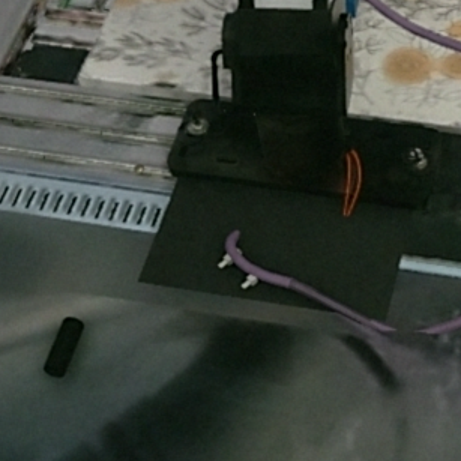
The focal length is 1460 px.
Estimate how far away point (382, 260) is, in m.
1.033
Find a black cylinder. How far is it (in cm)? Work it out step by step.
Position in the image: (68, 346)
Opposite edges: (51, 376), (75, 318)
Apparent size = sqrt((75 - 51)^2 + (376 - 318)^2) = 63 px
True size ≈ 4.1 cm
Depth = focal length * true size / apparent size = 1460 * 4.1 / 63 = 95.0 cm
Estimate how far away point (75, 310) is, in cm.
102.1
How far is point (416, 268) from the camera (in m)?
1.027
